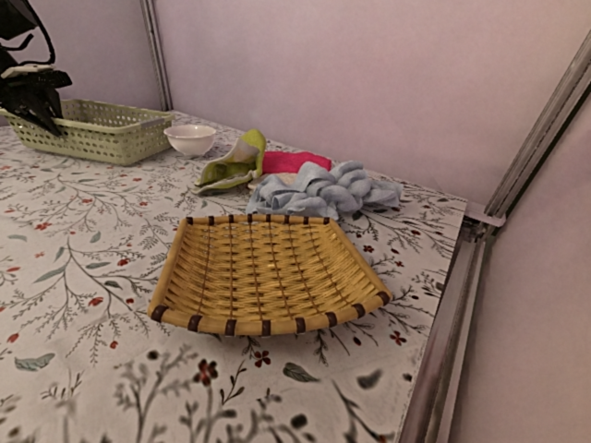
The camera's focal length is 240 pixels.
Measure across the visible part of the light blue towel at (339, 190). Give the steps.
Physical size ≈ 26.7 cm
Edges: (253, 192), (402, 189)
Apparent size = √((402 - 253)² + (192 - 189)²) = 149 px
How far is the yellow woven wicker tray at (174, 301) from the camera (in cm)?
22.2
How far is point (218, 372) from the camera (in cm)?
20.1
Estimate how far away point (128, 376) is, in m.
0.19
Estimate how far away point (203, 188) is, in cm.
42.7
